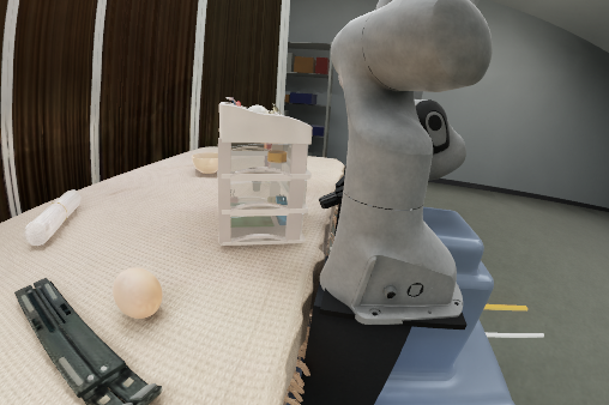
Before I pick it up, is the white drawer organizer located at (253, 201) wider than 7.3 cm? Reply YES or NO. YES.
the depth at the long black folded laptop stand located at (60, 325) (cm)? Approximately 24.7 cm.
Roughly how far is the long black folded laptop stand located at (60, 325) from the pinkish beige egg located at (146, 290) in the actual scene (cm)? Approximately 12.4 cm.
